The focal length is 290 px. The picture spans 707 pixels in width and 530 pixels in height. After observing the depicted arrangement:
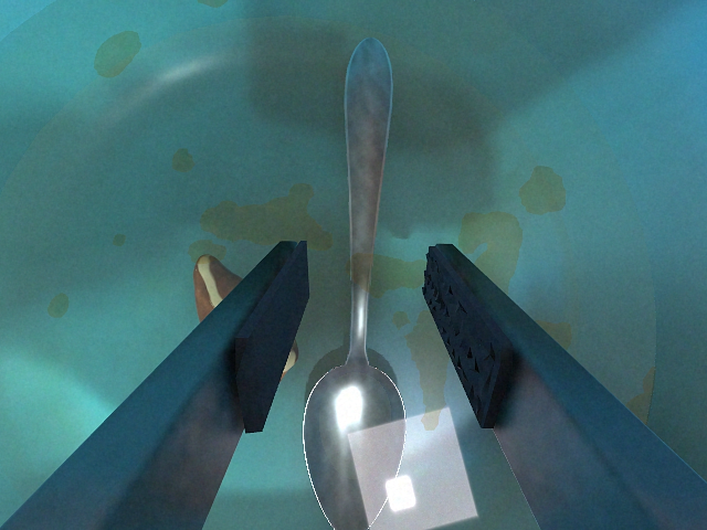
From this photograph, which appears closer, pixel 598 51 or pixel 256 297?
pixel 256 297

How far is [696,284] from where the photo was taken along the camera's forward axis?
0.090m

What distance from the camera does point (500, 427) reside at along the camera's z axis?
0.159 ft

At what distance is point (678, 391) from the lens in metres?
0.091

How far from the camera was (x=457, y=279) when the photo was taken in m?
0.068

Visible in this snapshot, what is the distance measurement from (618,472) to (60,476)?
0.051 meters

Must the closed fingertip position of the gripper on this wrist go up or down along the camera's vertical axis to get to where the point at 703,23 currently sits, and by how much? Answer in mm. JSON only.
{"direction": "up", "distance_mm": 68}

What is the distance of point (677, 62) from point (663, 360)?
0.094 m

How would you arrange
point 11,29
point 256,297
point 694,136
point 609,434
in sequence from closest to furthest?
point 609,434
point 256,297
point 694,136
point 11,29

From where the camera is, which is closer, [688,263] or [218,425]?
[218,425]

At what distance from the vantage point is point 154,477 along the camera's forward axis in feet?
0.095

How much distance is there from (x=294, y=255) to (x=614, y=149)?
0.120m

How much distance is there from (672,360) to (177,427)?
0.140 m

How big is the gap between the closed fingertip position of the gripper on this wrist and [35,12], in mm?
156

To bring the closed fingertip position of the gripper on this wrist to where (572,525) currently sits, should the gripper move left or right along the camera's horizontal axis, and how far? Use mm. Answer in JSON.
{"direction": "right", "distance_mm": 20}

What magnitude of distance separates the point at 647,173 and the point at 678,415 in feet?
0.262

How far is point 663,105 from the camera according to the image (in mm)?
89

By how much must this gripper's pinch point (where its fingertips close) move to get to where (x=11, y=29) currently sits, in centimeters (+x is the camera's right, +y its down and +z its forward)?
(-13.1, -8.9, 1.4)

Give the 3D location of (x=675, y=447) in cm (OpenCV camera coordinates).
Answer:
(10.1, 5.7, 8.9)

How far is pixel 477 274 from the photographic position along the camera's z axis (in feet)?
0.229

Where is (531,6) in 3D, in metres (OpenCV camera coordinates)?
(0.063, -0.091, 0.101)

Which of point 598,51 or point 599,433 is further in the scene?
point 598,51

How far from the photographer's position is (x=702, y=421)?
0.086 meters

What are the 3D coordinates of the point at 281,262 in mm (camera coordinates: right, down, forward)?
(-19, -1, 77)

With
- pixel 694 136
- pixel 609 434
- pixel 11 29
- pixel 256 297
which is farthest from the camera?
pixel 11 29

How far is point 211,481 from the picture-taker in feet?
0.133
